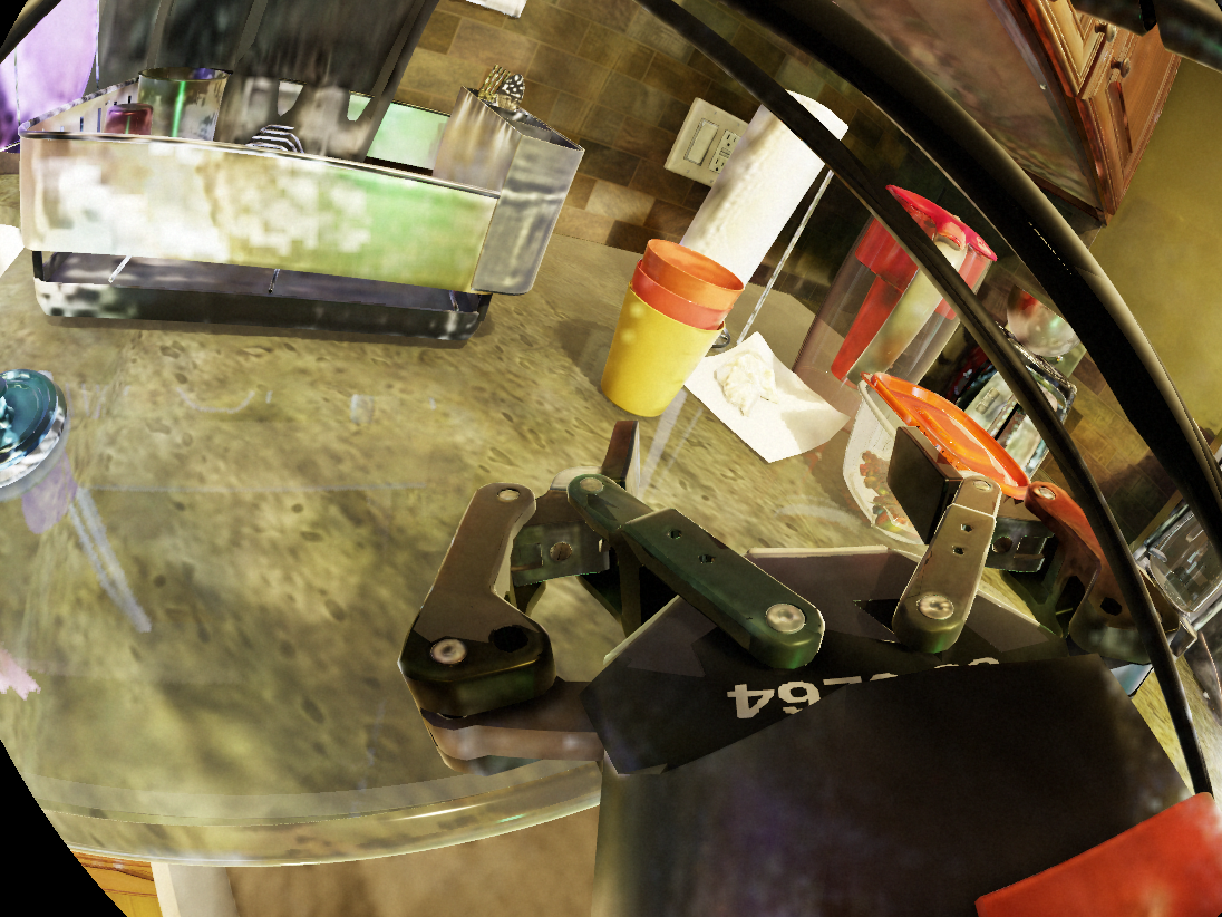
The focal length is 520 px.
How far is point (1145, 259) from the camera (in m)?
0.698
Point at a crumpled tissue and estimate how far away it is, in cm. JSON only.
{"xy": [742, 369], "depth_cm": 50.1}
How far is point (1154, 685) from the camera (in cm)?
36.7
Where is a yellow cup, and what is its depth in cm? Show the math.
Pixel: (640, 337)
Endpoints: (613, 338), (691, 373)
Apparent size = sqrt((691 - 613)**2 + (373 - 338)**2) = 85 px
Real size ~ 6.3 cm
Depth = focal length * real size / apparent size = 520 * 6.3 / 85 = 38.5 cm
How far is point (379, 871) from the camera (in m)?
0.182
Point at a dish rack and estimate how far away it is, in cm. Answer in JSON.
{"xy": [290, 266], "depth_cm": 24.0}
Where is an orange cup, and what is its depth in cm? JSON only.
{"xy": [688, 266], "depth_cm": 39.9}
